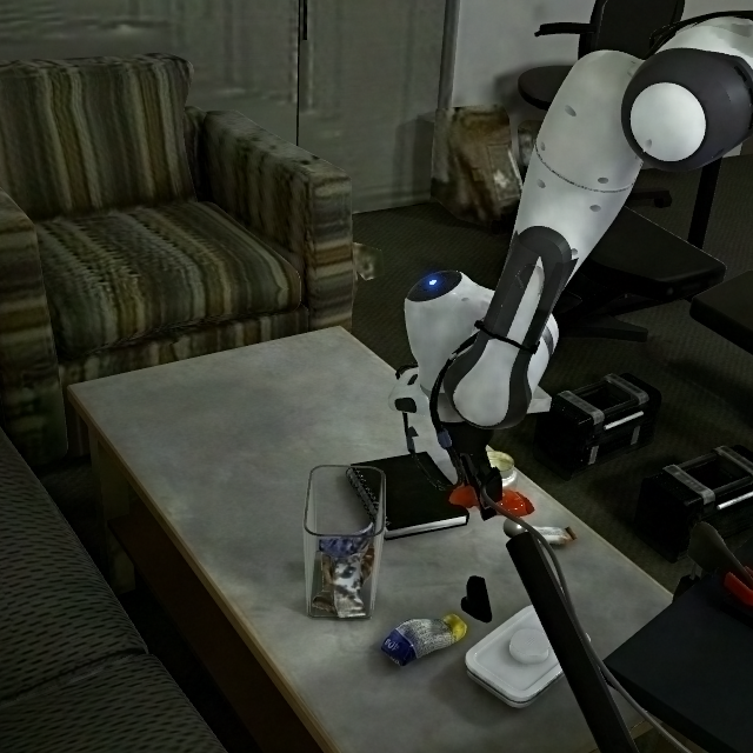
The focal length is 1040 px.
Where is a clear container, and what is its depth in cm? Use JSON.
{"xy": [341, 564], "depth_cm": 133.8}
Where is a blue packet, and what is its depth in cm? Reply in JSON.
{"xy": [442, 630], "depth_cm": 136.0}
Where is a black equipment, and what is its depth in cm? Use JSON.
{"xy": [746, 499], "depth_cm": 233.5}
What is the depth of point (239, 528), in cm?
154.1
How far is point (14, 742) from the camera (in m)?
1.243
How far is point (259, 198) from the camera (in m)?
2.566
